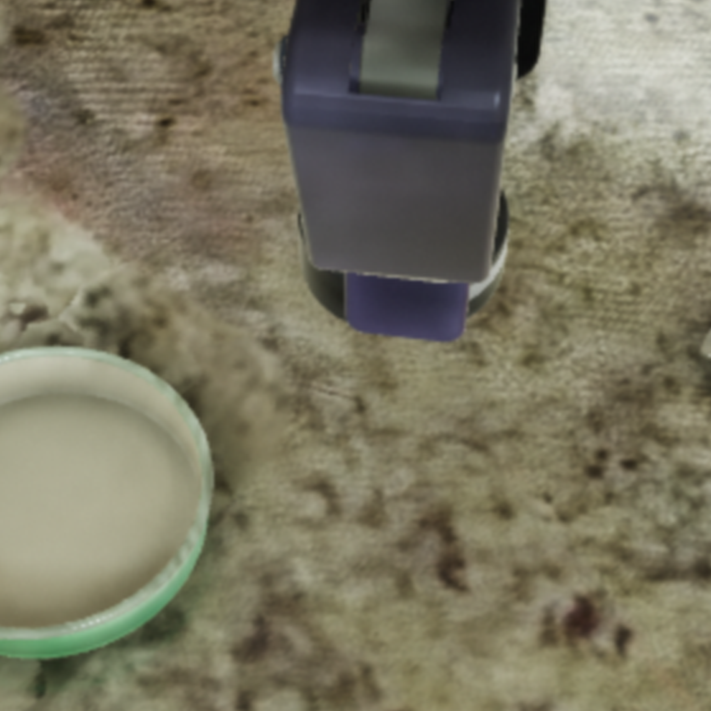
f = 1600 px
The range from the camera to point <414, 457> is 370 millimetres.
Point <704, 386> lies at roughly 383 millimetres from the camera.
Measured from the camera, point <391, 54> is 191 millimetres away.
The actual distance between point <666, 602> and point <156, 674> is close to 112 millimetres.
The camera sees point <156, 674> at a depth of 337 millimetres.
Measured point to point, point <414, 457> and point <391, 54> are 189 millimetres apart.
